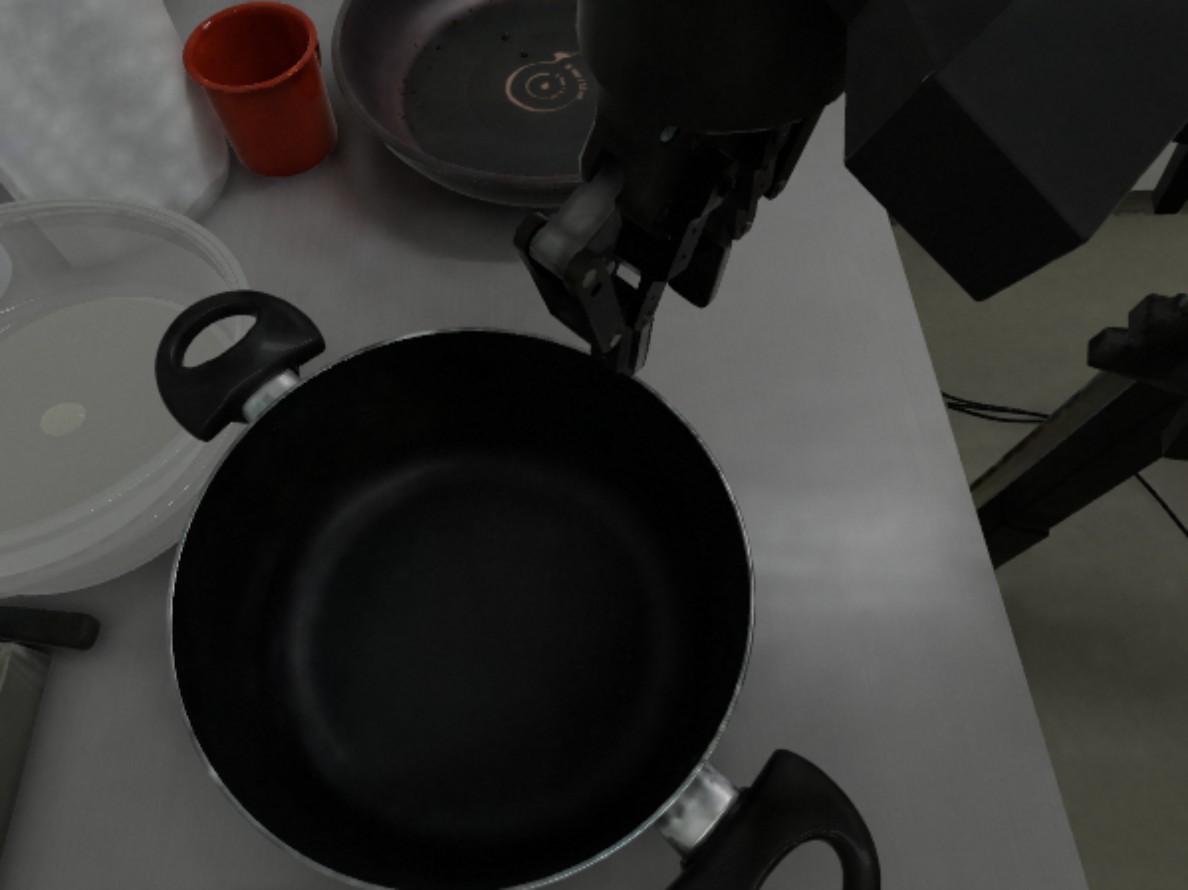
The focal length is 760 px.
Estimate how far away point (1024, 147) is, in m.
0.111
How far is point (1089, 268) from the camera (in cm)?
159.3
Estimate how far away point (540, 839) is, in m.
0.355
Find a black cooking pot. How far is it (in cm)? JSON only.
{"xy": [510, 569], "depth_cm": 42.2}
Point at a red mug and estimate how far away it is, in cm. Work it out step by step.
Location: (266, 111)
Edges: (210, 101), (323, 78)
Span in pixels = √((323 - 210)² + (101 - 78)²) = 115 px
Actual span ≈ 7.8 cm
Depth = focal length × actual span / span in pixels = 760 × 7.8 / 115 = 51.5 cm
